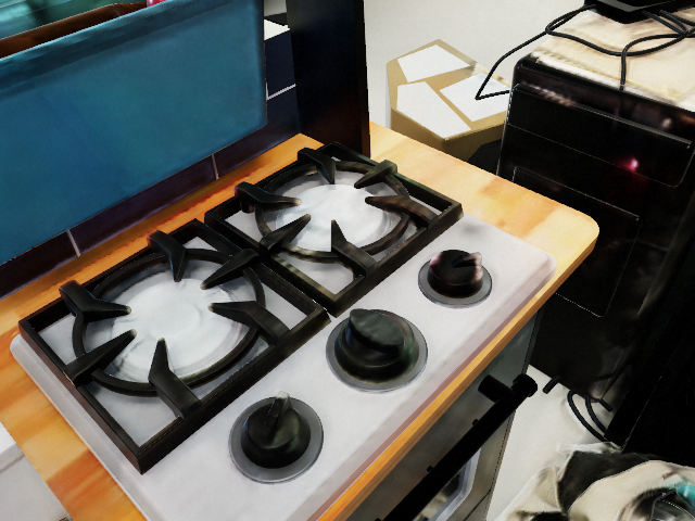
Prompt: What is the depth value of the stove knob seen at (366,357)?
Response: around 33.5 centimetres

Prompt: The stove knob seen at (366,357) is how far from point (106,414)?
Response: around 14.1 centimetres

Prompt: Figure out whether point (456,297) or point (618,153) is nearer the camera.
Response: point (456,297)

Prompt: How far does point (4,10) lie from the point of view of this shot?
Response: around 38.1 centimetres

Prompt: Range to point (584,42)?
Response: around 74.6 centimetres

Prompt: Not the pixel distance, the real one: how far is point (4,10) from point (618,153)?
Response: around 62.3 centimetres

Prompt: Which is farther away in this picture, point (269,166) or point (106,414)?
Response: point (269,166)

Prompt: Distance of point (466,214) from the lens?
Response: around 45.0 centimetres

